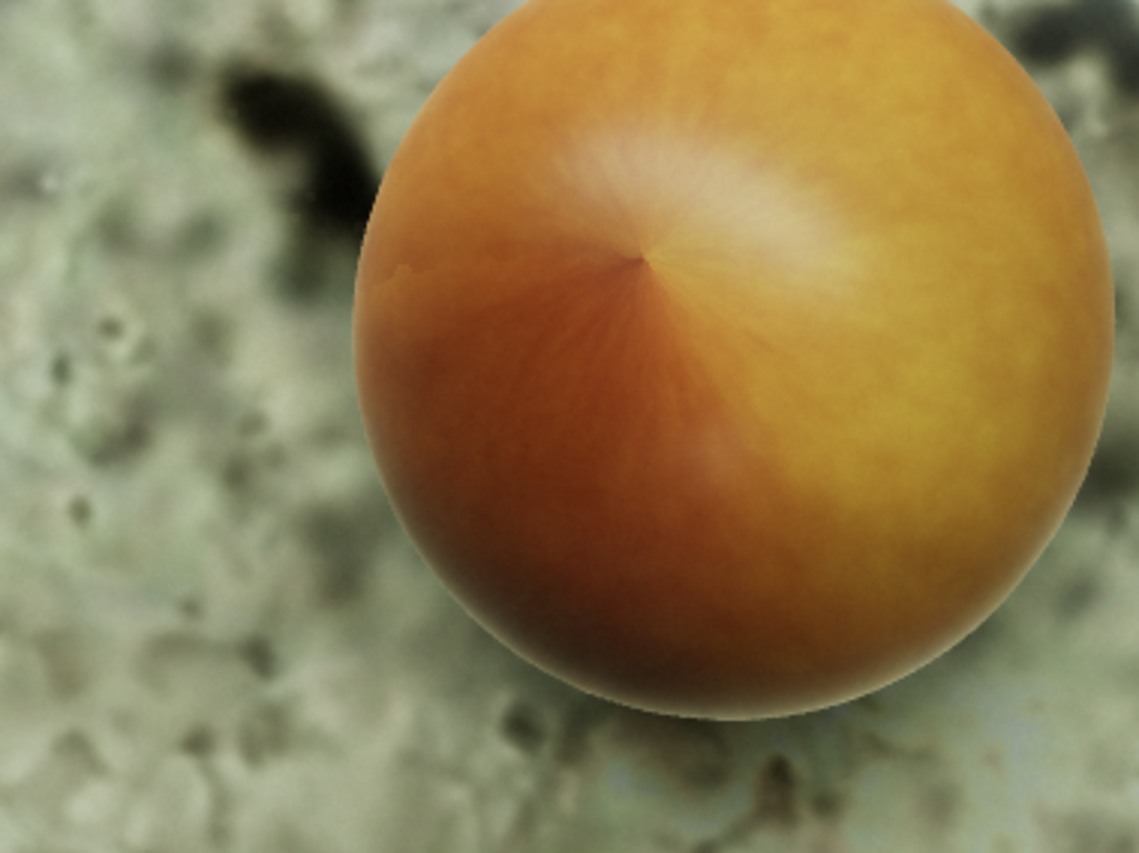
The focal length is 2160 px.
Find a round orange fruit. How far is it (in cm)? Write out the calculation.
Pixel: (665, 379)
Endpoints: (352, 328), (1114, 328)
Size in pixels = 1114 - 352 = 762 px
Physical size ≈ 5.7 cm
Depth = focal length × physical size / size in pixels = 2160 × 5.7 / 762 = 16.2 cm
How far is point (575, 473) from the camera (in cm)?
15.1
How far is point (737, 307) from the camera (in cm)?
14.7
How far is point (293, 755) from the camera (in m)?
0.20
